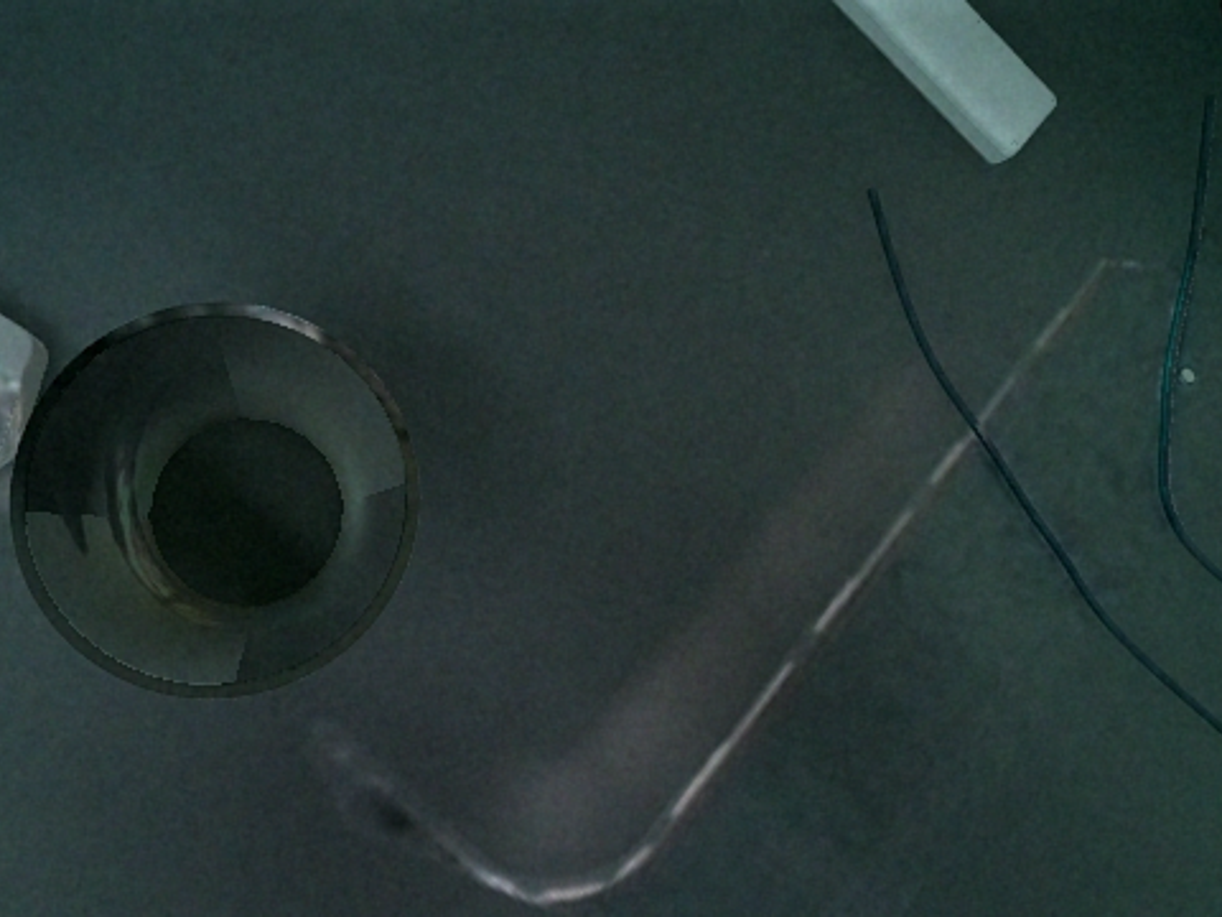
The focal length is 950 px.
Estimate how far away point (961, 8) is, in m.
0.744
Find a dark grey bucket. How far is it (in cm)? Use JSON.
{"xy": [189, 429], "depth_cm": 61.8}
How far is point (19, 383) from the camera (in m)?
0.581
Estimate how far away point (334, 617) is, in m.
0.477
